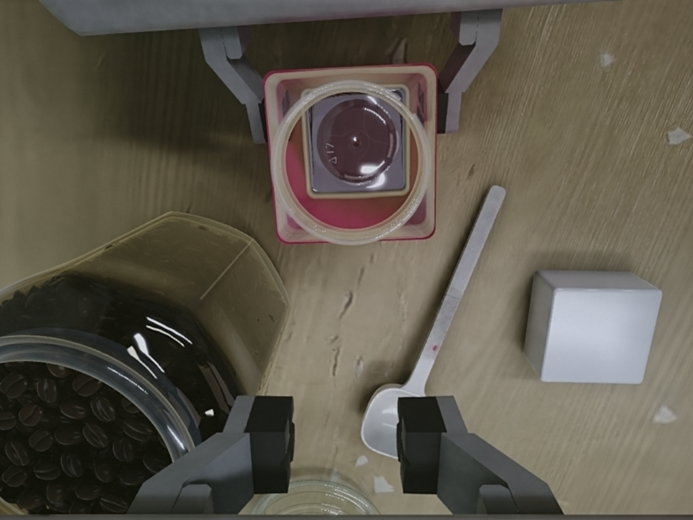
Need depth of the surface at [577, 304] from the camera. Round it.
=> 24 cm.
What's the z-distance of the coffee bean at [65, 433] from the camera? Round it.
=> 16 cm.
What's the depth of the white spoon at [384, 420] in this frame? Round it.
=> 30 cm.
What's the range from the camera to the pink container at [328, 176]? Round it.
=> 25 cm.
How far away does the surface at [579, 257] sit from the point where this was shot? Round it.
=> 26 cm.
is the surface at [185, 468] behind the surface at [451, 349] depth-wise
Write 1 for yes and 0 for no.
=> 0
